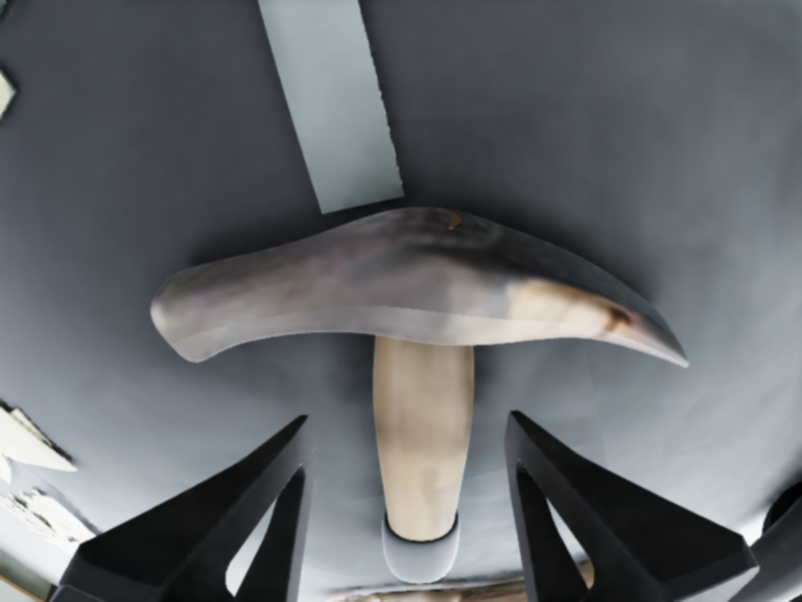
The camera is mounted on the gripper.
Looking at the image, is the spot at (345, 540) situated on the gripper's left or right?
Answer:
left
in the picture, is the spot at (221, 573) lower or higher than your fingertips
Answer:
lower
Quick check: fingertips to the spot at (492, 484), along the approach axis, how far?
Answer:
2.1 cm
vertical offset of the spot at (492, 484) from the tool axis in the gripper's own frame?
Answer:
5.2 cm down
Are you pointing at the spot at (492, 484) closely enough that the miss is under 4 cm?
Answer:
no
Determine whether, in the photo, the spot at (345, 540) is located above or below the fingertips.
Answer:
below
